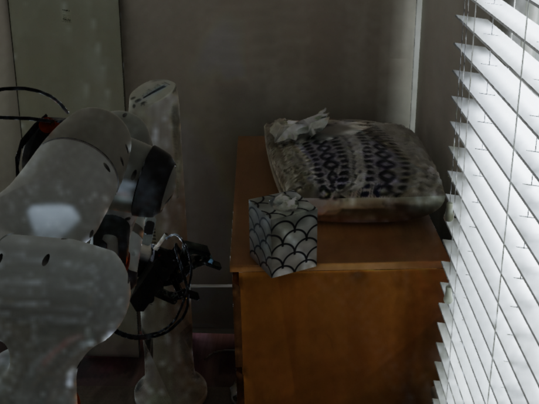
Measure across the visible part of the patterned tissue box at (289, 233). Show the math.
Physical size ≈ 15.1 cm
Edge pixels: (249, 234), (317, 233)
Size in pixels = √((317 − 249)² + (234 − 233)²) = 68 px
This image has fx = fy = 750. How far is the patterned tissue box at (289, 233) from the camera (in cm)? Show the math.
Depth = focal length × physical size / size in pixels = 750 × 15.1 / 68 = 166.5 cm
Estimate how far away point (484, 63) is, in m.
1.085
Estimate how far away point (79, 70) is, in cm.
234.9
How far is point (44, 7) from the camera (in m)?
2.294
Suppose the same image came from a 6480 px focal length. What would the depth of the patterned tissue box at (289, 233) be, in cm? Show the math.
Depth = focal length × physical size / size in pixels = 6480 × 15.1 / 68 = 1438.9 cm
